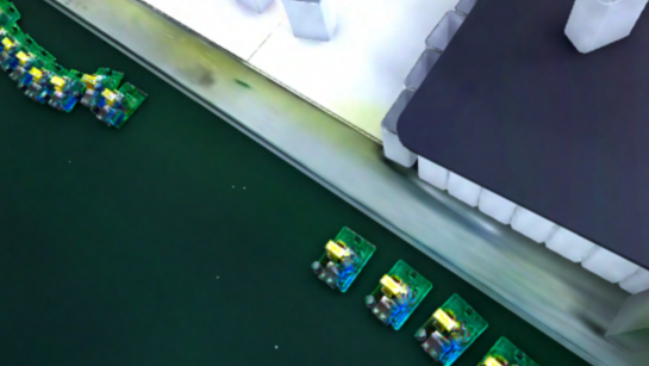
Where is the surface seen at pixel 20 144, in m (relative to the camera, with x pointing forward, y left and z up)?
(0.496, 0.295, 0.037)

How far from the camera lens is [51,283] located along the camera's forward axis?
432 millimetres

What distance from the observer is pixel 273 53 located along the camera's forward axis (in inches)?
18.37

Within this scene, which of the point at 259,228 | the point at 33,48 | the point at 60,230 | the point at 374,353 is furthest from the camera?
the point at 33,48

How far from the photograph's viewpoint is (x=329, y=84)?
1.453 feet

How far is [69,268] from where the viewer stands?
435 millimetres

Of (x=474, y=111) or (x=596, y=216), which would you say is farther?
(x=474, y=111)

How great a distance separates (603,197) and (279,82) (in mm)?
268

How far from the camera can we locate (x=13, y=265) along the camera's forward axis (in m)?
0.445

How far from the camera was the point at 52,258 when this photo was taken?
1.448 feet

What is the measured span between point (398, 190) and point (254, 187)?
122 mm

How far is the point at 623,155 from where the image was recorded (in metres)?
0.316

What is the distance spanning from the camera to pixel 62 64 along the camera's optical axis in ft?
1.731

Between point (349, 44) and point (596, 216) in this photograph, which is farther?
point (349, 44)

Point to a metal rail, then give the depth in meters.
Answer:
[478,241], 0.369 meters

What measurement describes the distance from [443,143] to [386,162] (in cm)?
7.2

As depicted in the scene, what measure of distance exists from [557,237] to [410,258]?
0.342 feet

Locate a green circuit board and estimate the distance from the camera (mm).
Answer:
(41, 61), 522 mm

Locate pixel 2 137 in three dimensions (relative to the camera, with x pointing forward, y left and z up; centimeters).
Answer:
(50.4, 31.7, 4.5)
